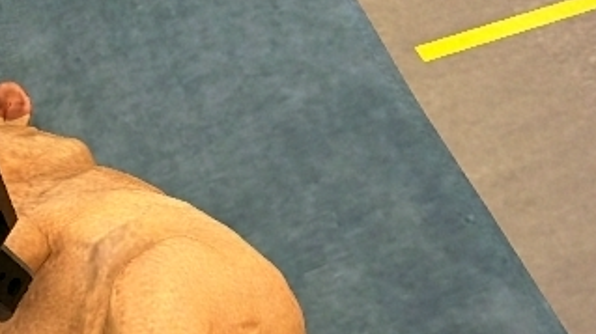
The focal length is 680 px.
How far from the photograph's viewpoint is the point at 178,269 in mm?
231

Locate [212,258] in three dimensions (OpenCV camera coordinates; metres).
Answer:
(-0.032, 0.034, 0.249)

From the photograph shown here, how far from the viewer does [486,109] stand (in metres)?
1.524

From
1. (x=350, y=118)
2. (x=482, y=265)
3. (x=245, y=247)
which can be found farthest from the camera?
(x=350, y=118)

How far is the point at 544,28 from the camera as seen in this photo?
1657mm

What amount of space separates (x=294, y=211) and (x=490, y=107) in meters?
1.108

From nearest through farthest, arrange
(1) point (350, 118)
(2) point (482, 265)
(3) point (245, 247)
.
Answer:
(3) point (245, 247)
(2) point (482, 265)
(1) point (350, 118)

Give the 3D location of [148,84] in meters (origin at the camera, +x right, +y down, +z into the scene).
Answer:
(-0.122, -0.067, 0.541)

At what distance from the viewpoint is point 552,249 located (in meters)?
1.389

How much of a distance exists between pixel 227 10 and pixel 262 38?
0.042 metres

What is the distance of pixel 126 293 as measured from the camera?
21.5 centimetres

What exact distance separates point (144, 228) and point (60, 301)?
42 millimetres

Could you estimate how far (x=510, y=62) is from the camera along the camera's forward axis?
159.5 cm

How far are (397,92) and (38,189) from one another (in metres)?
0.365

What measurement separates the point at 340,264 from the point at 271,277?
233 mm

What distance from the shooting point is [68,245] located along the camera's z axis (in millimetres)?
249

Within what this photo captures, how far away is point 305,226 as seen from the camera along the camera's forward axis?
1.656ft

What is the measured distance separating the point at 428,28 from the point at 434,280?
118.8 centimetres

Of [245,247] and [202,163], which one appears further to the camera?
[202,163]

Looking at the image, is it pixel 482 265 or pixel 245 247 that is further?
pixel 482 265

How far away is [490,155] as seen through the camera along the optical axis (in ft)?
4.819

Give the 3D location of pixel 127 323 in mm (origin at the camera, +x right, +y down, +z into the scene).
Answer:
(-54, 50, 209)
